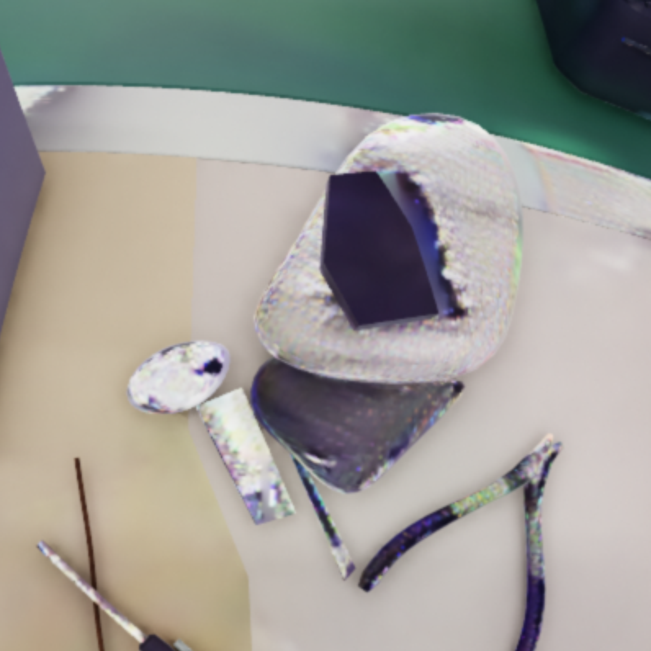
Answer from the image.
The image puts the small whitish rectangular block at x=255, y=480 at a depth of 12 inches.
Depth comparison of the bag at x=417, y=200 and the surface at x=563, y=53: the farther is the surface at x=563, y=53.
The camera sees the surface at x=489, y=202 at a depth of 13 inches.
Between the surface at x=368, y=148 and the surface at x=134, y=617, the one lying at greater depth is the surface at x=368, y=148.
From where the picture was taken, the surface at x=452, y=72 is about 16 inches away.
The actual distance between the small whitish rectangular block at x=255, y=480 and the surface at x=489, y=202 is close to 8 inches.
